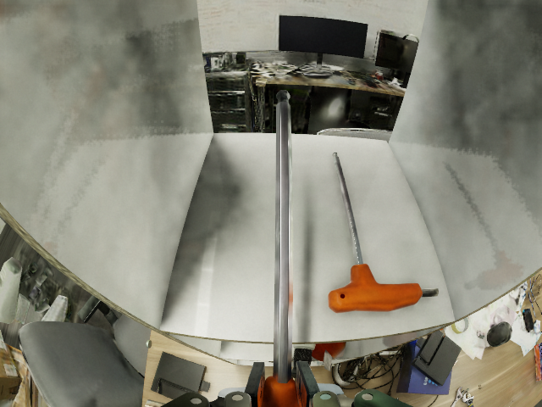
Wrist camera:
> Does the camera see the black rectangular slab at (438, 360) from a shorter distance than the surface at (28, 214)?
No.
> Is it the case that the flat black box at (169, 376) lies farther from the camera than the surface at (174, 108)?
Yes.
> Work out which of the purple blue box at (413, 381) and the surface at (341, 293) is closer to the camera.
The surface at (341, 293).
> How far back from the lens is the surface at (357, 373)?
0.605 m.
